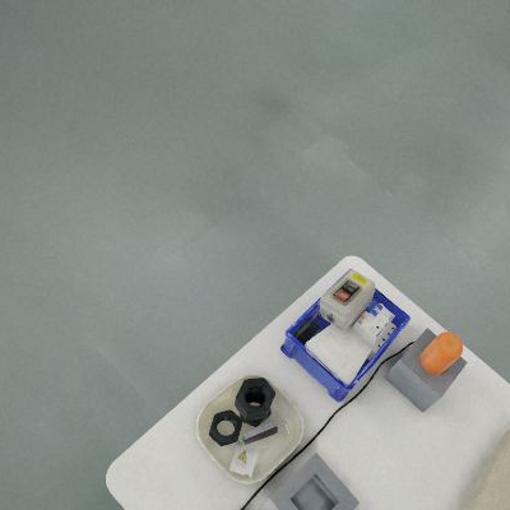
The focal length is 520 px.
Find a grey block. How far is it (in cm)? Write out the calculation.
Location: (417, 386)
Opposite edges: (405, 353), (447, 389)
Apparent span = sqrt((447 - 405)^2 + (389 - 353)^2) = 55 px
Real span ≈ 8.9 cm
Depth = focal length * real span / apparent span = 520 * 8.9 / 55 = 84.1 cm
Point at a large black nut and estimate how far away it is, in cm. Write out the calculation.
Location: (249, 412)
Opposite edges: (244, 418), (264, 378)
Apparent span = sqrt((264 - 244)^2 + (418 - 378)^2) = 45 px
Real span ≈ 6.6 cm
Depth = focal length * real span / apparent span = 520 * 6.6 / 45 = 76.3 cm
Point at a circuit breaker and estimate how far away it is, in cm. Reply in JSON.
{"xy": [374, 332], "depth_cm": 88.7}
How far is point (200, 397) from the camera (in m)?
0.827
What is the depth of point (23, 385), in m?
1.468
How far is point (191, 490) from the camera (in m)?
0.749
